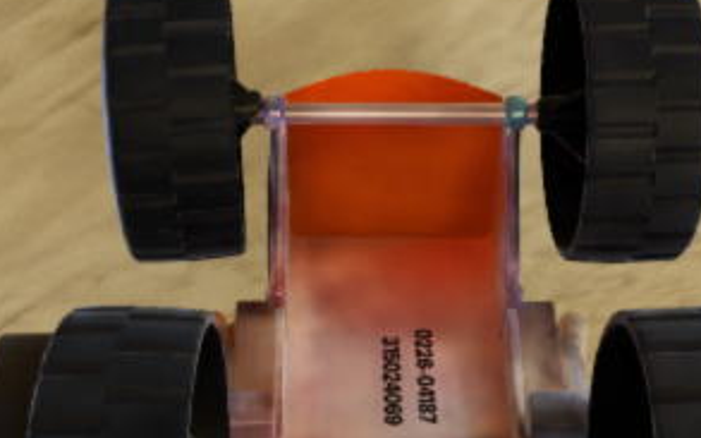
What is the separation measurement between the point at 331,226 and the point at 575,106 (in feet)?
0.091

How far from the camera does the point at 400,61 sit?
0.191 meters

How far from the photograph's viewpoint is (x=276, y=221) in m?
0.126

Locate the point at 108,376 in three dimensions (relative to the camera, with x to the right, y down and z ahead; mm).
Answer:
(-16, 10, 91)

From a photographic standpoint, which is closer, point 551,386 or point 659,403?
point 659,403

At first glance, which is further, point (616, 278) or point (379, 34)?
point (616, 278)

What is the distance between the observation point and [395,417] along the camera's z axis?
12.5 centimetres

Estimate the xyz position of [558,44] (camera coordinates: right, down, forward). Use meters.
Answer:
(0.021, -0.017, 0.138)

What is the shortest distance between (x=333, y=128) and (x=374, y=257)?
0.015 m

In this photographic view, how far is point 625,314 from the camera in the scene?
10.0cm

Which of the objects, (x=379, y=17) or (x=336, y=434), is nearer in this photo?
(x=336, y=434)

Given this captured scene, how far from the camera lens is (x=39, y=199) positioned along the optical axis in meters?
0.201

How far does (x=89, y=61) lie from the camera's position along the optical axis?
0.189 meters

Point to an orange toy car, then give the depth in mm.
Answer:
(383, 192), 137 mm

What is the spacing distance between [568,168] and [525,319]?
0.066 ft

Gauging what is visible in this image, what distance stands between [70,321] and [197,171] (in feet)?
0.077

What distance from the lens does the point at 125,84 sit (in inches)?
4.49

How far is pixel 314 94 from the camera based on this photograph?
0.130m
